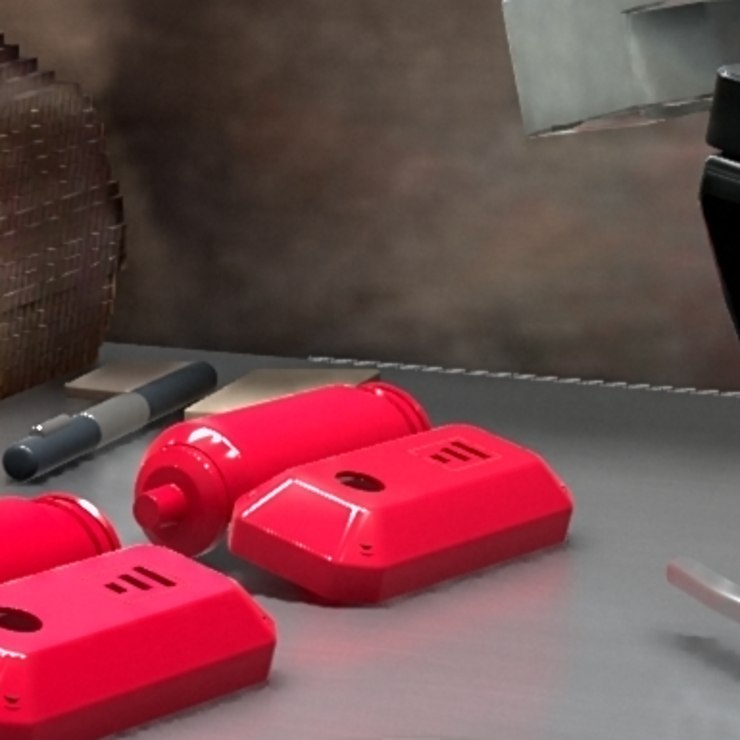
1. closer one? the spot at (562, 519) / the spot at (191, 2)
the spot at (562, 519)
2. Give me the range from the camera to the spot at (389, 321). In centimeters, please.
around 112.7 centimeters
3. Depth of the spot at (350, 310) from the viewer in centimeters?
around 113.1 centimeters
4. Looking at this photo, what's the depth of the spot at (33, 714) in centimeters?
around 72.3 centimeters
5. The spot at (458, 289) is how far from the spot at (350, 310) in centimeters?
around 3.4 centimeters
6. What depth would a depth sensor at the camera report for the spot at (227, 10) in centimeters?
around 113.0 centimeters
